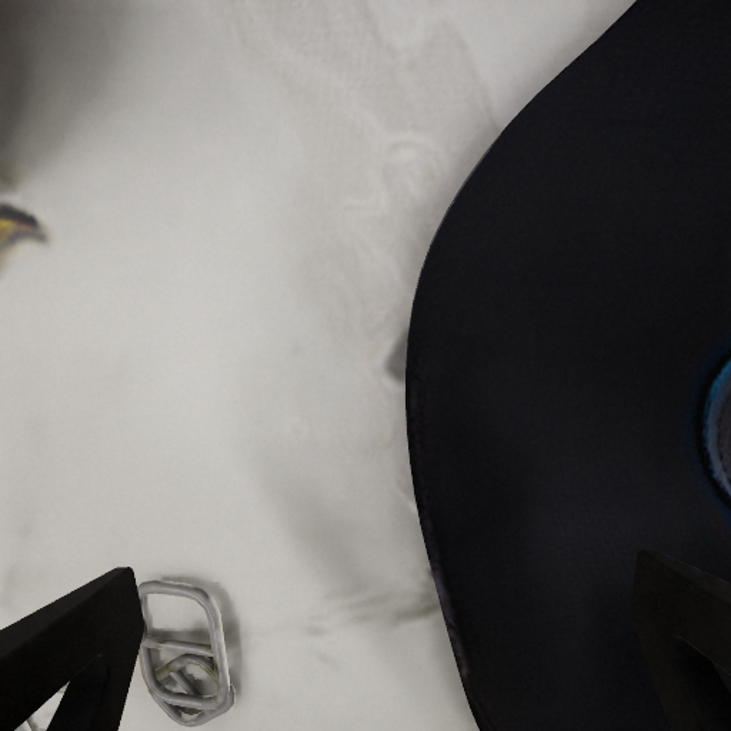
(1) What's the depth of the surface at (213, 646) in this frame?
(1) 151 mm (2) 86 mm
Solution: (1) 151 mm
(2) What depth does the camera see the small buckle at (213, 611) at?
(1) 410 mm (2) 247 mm (3) 148 mm (4) 89 mm
Solution: (3) 148 mm
(3) Quick sanity check: the surface at (443, 230) more than 60 mm out from the camera?
(1) Yes (2) No
Solution: (1) Yes
(4) How far is the small buckle at (213, 611) located from the surface at (199, 653), in mm?
Solution: 13 mm.
(5) Camera-wise, the surface at (547, 297) or the surface at (199, 653), which is closer?
(1) the surface at (199, 653) (2) the surface at (547, 297)
Solution: (2) the surface at (547, 297)
(6) What distance is the surface at (626, 400) from the camera at?
(1) 126 mm (2) 387 mm (3) 266 mm (4) 183 mm
Solution: (1) 126 mm
(7) what depth is the surface at (524, 380) at
(1) 77 mm (2) 124 mm (3) 48 mm
Solution: (2) 124 mm
(8) What distance separates the surface at (443, 230) from the surface at (626, 400)?
(1) 179 mm (2) 29 mm (3) 97 mm (4) 53 mm
Solution: (4) 53 mm
